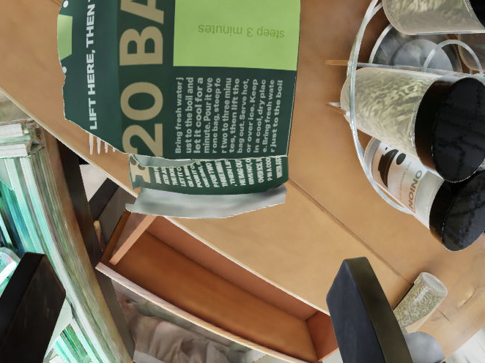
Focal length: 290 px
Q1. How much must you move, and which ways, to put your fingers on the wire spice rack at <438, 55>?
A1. 18.2 centimetres right; 5.8 centimetres up; 12.0 centimetres forward.

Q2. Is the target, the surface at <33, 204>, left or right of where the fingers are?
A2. Left.

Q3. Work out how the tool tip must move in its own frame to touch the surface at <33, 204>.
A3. 19.8 centimetres left; 12.1 centimetres down; 16.6 centimetres forward.

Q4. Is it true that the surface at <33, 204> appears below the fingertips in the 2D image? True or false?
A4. False.

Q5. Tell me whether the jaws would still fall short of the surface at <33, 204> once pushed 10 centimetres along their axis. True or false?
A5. True.

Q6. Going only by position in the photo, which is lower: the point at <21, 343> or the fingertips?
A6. The point at <21, 343>.

